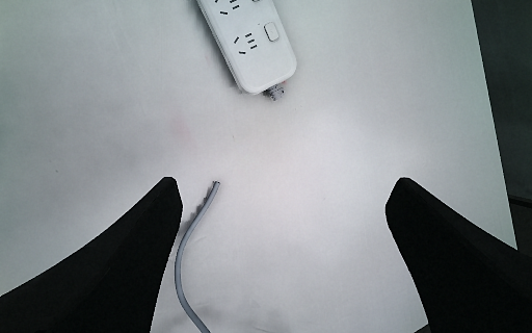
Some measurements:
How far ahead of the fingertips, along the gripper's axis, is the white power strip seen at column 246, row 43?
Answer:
~8 inches
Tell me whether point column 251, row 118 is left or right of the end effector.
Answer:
left
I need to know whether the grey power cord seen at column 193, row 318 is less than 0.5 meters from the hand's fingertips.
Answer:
yes
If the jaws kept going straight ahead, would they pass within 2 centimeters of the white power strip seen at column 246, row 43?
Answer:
no
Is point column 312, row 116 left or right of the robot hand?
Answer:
right
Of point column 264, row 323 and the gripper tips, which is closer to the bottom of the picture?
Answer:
point column 264, row 323
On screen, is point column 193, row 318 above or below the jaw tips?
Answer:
below
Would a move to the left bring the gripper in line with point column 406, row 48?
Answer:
no
